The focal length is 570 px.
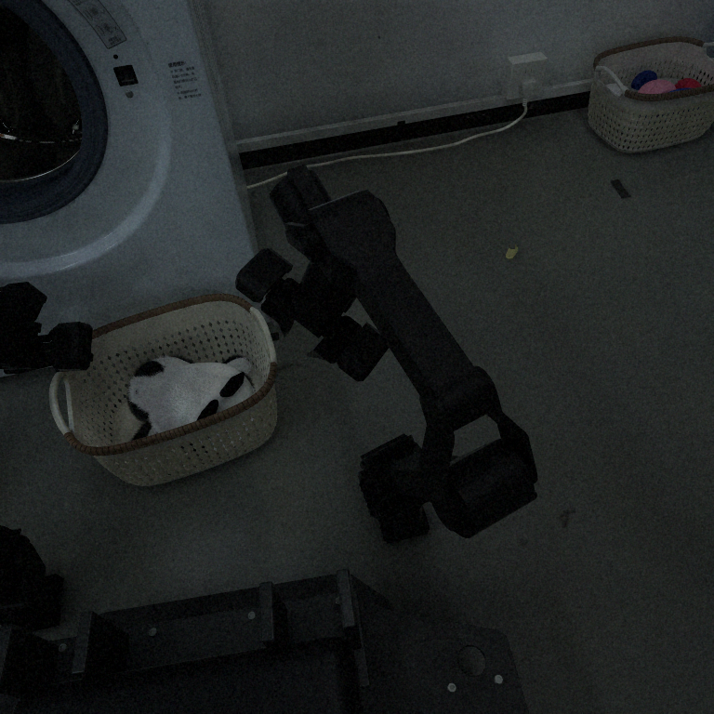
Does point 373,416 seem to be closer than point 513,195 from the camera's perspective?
Yes

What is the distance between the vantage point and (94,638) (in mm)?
503

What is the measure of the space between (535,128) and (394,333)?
118.1 centimetres

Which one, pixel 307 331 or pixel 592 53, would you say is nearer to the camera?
pixel 307 331

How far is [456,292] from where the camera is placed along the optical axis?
42.58 inches

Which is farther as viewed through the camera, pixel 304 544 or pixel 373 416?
pixel 373 416

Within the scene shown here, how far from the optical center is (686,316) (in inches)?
39.90

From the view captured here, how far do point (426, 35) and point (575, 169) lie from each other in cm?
44.5

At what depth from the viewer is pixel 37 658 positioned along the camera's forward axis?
53.4 cm

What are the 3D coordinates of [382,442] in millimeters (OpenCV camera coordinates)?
(40, 133, 891)

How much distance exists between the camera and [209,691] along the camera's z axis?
48.4cm

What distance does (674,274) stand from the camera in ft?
3.54

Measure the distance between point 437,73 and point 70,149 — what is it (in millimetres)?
804

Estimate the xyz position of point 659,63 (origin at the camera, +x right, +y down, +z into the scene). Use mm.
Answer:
(728, -706, 1374)

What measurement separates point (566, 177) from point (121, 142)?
3.146 ft

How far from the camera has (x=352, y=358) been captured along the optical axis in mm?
638

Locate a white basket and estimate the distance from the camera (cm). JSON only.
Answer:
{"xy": [110, 339], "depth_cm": 87.0}

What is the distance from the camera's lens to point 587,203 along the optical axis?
4.014ft
